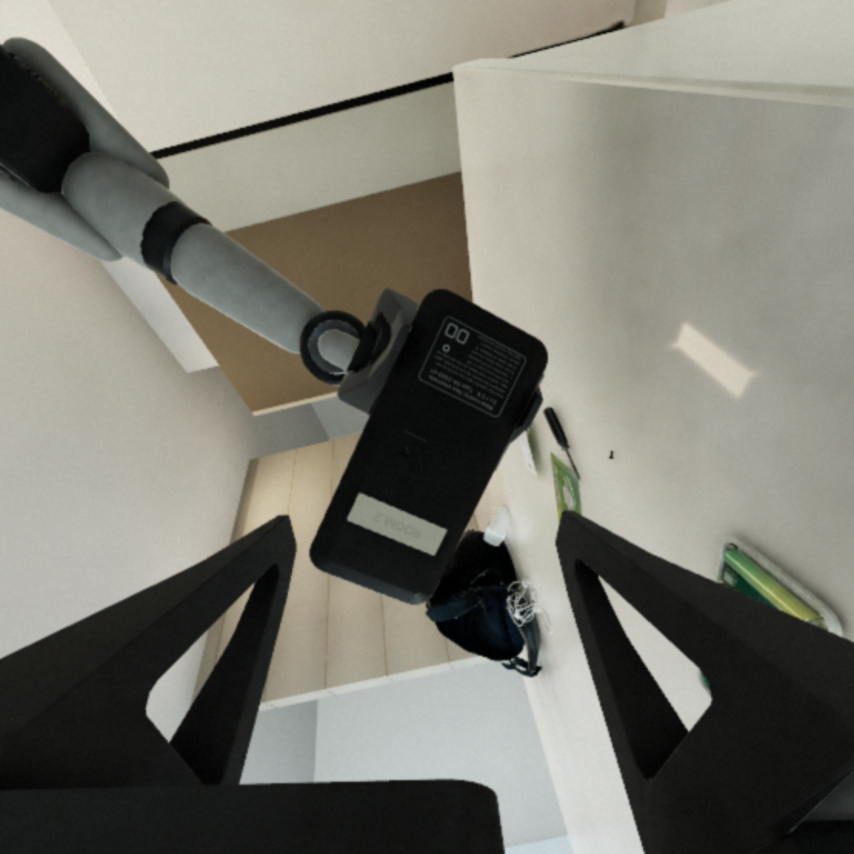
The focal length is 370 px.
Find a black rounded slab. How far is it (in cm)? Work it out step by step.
Pixel: (433, 405)
Edge pixels: (358, 585), (493, 314)
Size in the image = √((493 − 358)² + (585 − 314)²) = 303 px
True size ≈ 12.6 cm
Distance = focal length × true size / size in the image = 370 × 12.6 / 303 = 15.4 cm
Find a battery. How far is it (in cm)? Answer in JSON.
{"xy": [767, 582], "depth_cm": 16.6}
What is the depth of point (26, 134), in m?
0.26
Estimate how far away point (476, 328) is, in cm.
14.8
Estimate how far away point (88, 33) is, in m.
1.08
